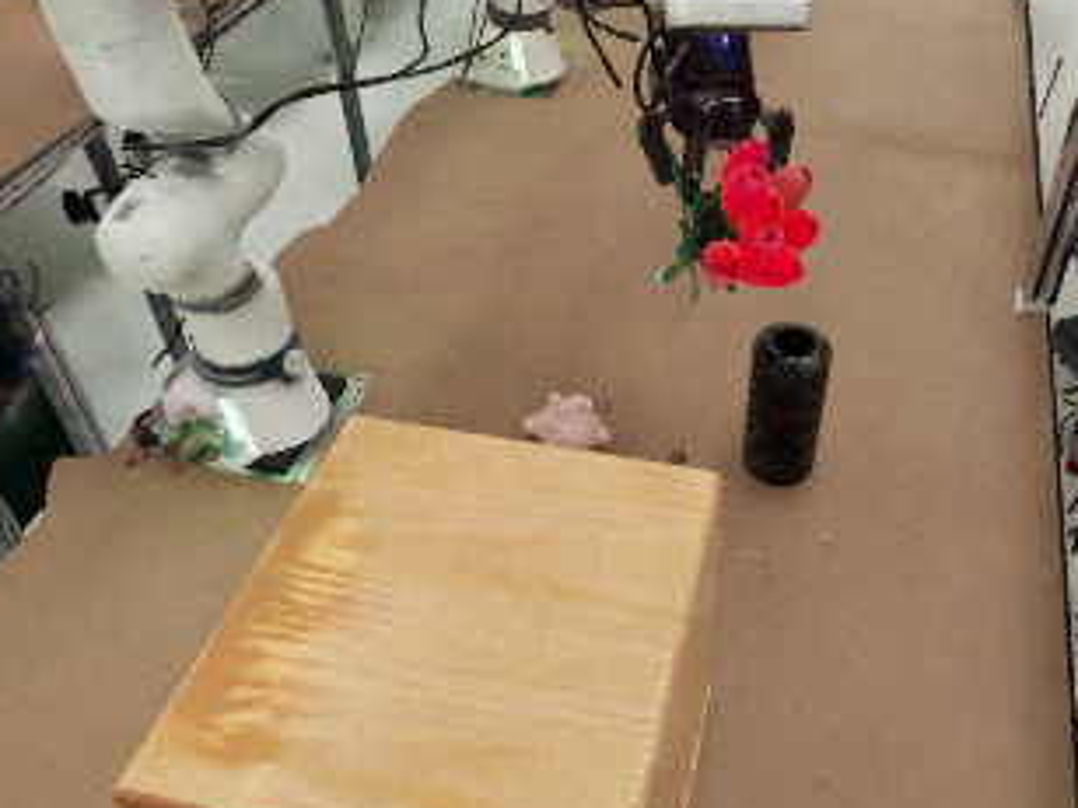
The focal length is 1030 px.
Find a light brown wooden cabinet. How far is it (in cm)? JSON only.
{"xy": [397, 690], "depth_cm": 70.1}
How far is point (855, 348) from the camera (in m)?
1.49
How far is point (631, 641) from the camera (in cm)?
73.3
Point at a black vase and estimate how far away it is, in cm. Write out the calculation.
Pixel: (785, 435)
Opposite edges: (773, 486), (796, 322)
Span in pixels = sqrt((796 - 773)^2 + (486 - 322)^2) = 166 px
Real span: about 21.0 cm
Depth = focal length * real span / span in pixels = 1030 * 21.0 / 166 = 130.3 cm
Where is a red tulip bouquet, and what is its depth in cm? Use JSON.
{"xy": [771, 250], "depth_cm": 77.4}
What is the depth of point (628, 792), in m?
0.65
